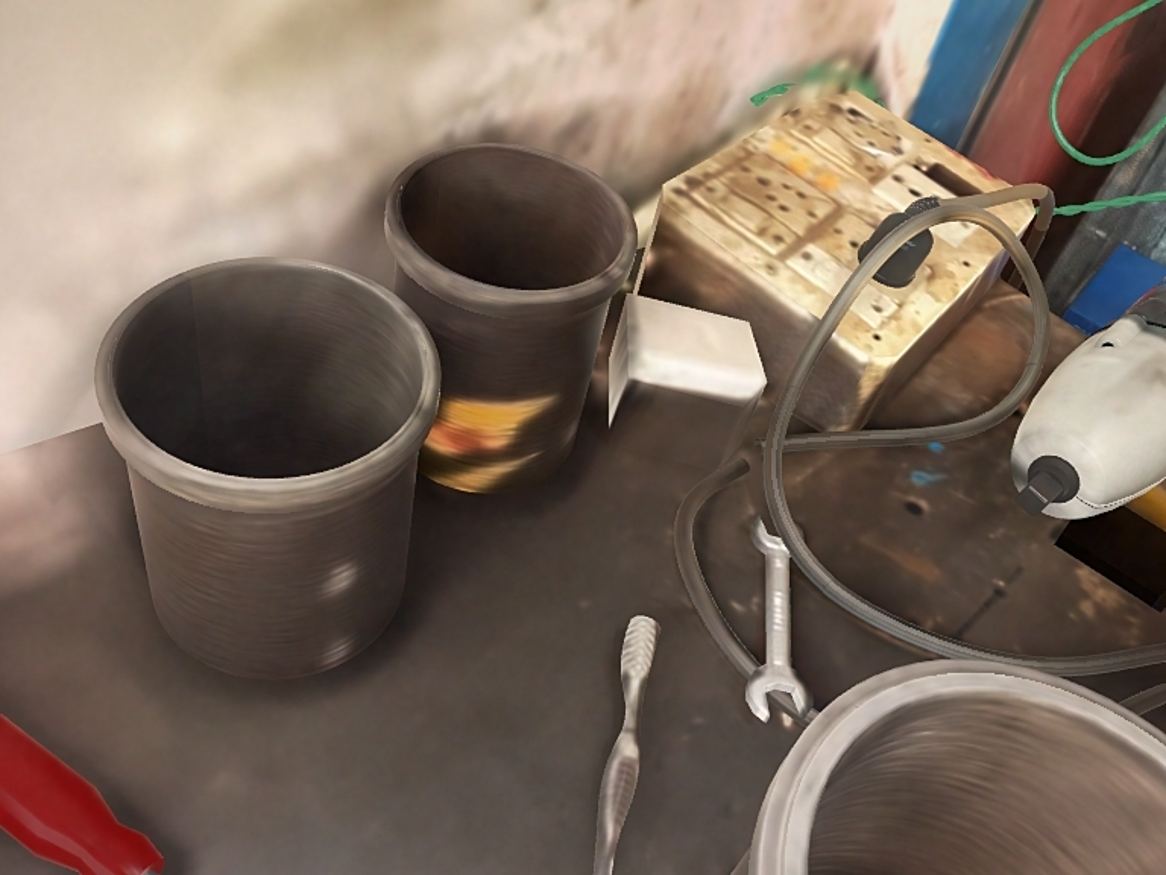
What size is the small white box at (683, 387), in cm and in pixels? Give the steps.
Actual size ≈ 7.3 cm
Endpoints: (666, 458), (702, 311)
Size in the image = √((702 − 666)² + (458 − 311)²) = 151 px
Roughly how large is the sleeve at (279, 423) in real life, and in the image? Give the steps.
Actual size ≈ 15.4 cm
Endpoints: (233, 259), (346, 660)
Size in the image = √((346 − 233)² + (660 − 259)²) = 417 px
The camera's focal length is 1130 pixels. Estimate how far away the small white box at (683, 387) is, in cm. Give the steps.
Distance from the camera = focal length × actual size ÷ size in the image = 1130 × 7.3 ÷ 151 = 54.6 cm
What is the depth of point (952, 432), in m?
0.57
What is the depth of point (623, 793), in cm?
40.8
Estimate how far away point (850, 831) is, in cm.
31.3
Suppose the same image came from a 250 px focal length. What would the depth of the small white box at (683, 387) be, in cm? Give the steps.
Distance from the camera = focal length × actual size ÷ size in the image = 250 × 7.3 ÷ 151 = 12.1 cm
